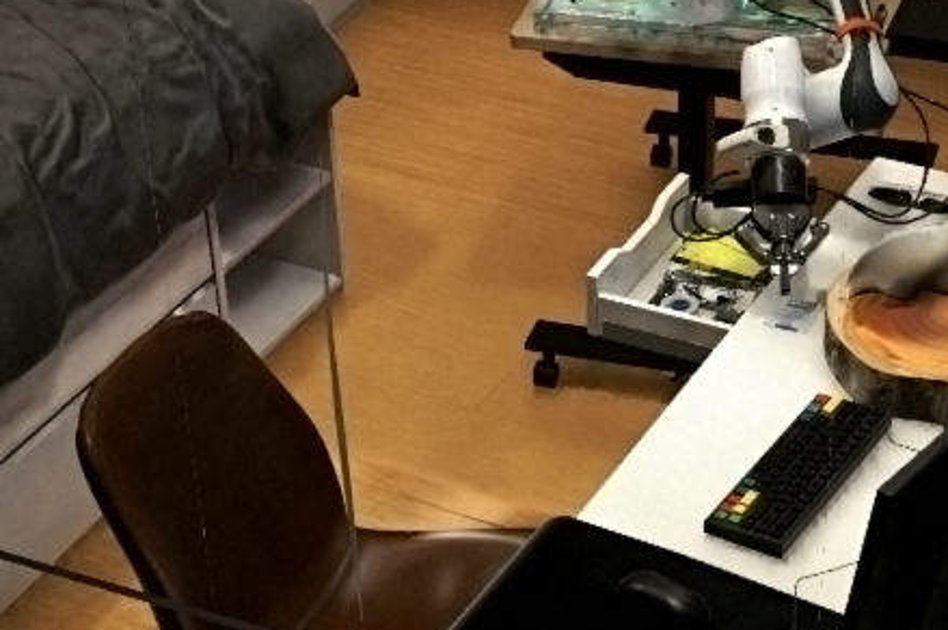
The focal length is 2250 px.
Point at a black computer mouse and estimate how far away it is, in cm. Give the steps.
Pixel: (657, 596)
Opposite edges: (619, 582), (706, 625)
Apparent size = sqrt((706 - 619)**2 + (625 - 582)**2) = 97 px
Actual size ~ 11.4 cm
Distance from the camera = focal length * actual size / apparent size = 2250 * 11.4 / 97 = 264.4 cm
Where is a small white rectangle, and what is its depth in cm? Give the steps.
Pixel: (797, 318)
Opposite edges: (773, 310), (815, 319)
Apparent size = sqrt((815 - 773)**2 + (319 - 310)**2) = 43 px
Actual size ~ 5.8 cm
Distance from the camera = focal length * actual size / apparent size = 2250 * 5.8 / 43 = 303.5 cm
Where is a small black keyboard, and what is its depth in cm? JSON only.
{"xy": [802, 488], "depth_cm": 269.4}
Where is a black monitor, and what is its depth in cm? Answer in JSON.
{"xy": [927, 594], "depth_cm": 216.0}
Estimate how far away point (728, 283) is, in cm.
337.0
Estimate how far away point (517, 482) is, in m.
3.996
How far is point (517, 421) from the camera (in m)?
4.142
